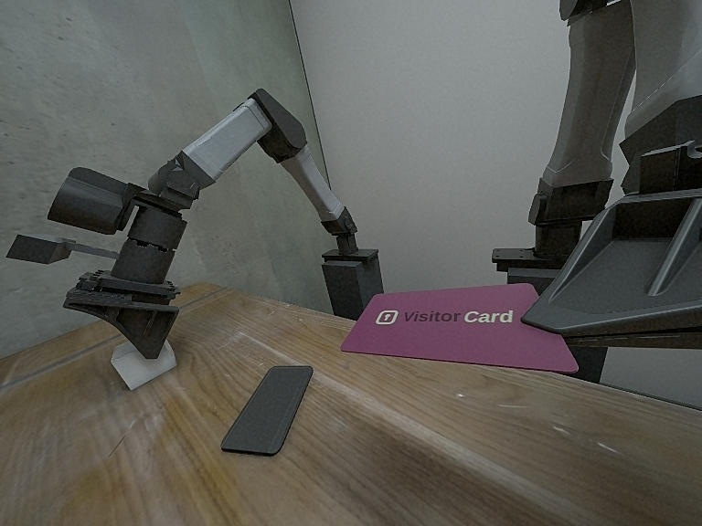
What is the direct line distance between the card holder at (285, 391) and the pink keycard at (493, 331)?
About 233 mm apart.
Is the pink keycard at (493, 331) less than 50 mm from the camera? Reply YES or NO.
NO.
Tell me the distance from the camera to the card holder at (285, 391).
Close to 234 mm.
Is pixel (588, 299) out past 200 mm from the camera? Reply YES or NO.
NO.
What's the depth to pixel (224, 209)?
I'd say 841 mm.
